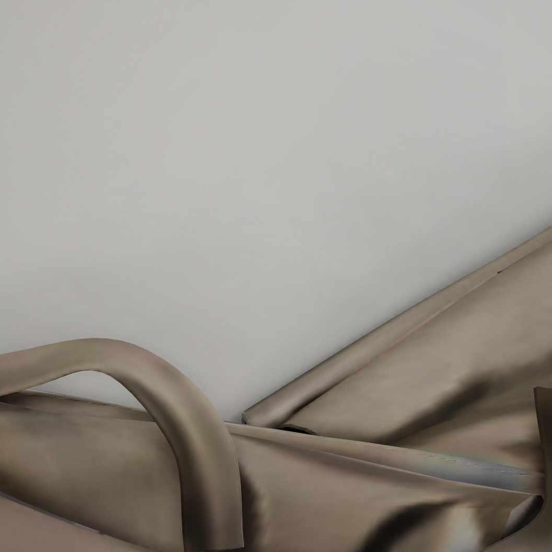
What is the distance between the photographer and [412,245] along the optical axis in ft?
1.332

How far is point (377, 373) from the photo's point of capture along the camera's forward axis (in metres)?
0.356

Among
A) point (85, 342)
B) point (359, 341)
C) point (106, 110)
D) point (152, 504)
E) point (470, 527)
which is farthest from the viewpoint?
point (106, 110)

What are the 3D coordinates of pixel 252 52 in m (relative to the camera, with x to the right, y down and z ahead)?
(-0.011, -0.108, 0.450)

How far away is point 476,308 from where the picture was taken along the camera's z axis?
0.357m

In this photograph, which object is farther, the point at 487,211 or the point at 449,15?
the point at 449,15

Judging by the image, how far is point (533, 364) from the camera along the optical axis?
0.347m

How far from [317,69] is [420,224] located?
0.093 metres

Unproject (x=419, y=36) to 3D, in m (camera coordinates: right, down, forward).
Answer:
(0.069, -0.114, 0.446)

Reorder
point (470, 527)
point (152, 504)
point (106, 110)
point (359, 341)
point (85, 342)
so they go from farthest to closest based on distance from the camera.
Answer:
point (106, 110), point (359, 341), point (85, 342), point (152, 504), point (470, 527)

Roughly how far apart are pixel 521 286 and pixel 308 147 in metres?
0.124

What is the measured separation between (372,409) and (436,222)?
9.9 cm

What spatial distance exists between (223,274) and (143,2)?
153mm

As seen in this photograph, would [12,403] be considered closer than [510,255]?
Yes

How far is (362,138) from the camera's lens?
0.428 m

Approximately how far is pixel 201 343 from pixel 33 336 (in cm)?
7.2

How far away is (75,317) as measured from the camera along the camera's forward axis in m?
0.405

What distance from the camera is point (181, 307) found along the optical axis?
40.3cm

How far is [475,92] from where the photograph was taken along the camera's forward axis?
1.419ft

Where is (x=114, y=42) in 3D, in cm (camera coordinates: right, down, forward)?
(-7.9, -11.4, 45.8)

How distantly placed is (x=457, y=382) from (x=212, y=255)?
0.124 metres

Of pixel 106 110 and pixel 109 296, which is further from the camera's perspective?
pixel 106 110

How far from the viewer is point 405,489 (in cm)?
29.4
